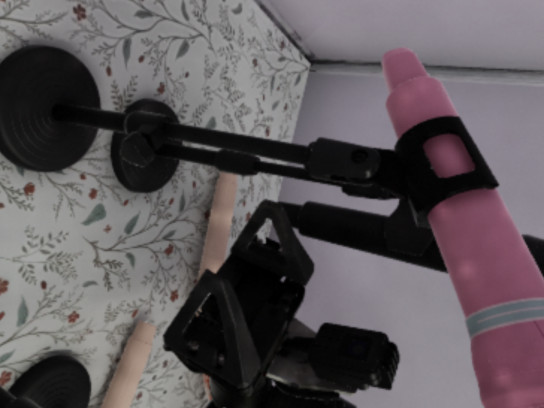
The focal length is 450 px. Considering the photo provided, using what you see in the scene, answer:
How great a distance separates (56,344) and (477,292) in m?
0.418

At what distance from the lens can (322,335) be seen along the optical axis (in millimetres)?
332

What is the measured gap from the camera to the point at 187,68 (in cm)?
55.8

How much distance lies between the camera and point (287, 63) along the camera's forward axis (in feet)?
2.620

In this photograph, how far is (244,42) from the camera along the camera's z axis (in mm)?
662

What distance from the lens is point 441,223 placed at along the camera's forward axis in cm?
23.1

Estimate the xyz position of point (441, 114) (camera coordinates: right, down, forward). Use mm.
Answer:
(86, -48, 253)

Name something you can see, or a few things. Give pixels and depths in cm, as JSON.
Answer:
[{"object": "black microphone", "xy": [338, 223], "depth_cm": 38.9}, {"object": "black stand", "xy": [65, 117], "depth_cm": 36.3}]

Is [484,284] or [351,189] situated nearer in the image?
[484,284]

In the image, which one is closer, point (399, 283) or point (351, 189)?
point (351, 189)

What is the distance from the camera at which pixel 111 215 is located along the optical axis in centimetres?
49.1

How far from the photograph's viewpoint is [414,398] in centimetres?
79.9

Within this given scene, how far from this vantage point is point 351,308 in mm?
860

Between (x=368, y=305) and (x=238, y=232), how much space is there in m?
0.275

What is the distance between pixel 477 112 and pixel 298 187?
33.7cm

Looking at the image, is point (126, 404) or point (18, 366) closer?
point (18, 366)

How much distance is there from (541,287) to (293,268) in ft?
0.581

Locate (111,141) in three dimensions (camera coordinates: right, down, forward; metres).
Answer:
(-0.176, -0.069, 0.465)
